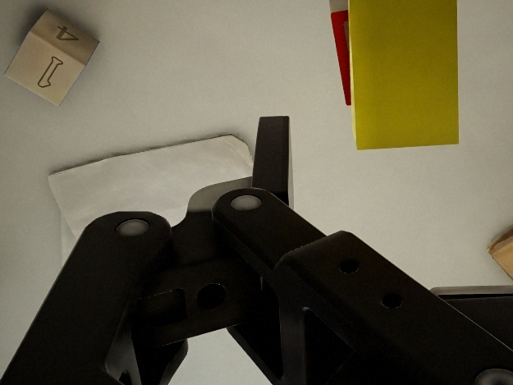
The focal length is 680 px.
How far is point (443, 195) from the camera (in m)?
0.420
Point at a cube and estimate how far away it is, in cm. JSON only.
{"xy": [45, 73], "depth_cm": 33.3}
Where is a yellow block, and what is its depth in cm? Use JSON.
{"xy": [383, 73], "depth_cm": 18.6}
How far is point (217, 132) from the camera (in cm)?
39.0
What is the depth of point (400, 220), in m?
0.431
